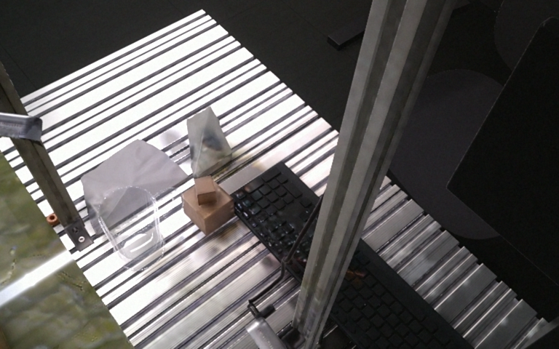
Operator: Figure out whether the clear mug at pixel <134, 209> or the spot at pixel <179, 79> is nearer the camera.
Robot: The clear mug at pixel <134, 209>.
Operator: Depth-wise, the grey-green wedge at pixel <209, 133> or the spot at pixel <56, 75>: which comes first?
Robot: The grey-green wedge at pixel <209, 133>.
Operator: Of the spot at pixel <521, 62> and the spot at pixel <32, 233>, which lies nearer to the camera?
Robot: The spot at pixel <521, 62>.
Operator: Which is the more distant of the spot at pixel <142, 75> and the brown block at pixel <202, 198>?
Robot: The spot at pixel <142, 75>.
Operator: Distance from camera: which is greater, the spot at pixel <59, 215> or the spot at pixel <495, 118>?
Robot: The spot at pixel <59, 215>.
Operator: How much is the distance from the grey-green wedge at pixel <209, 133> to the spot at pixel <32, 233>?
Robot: 0.342m.
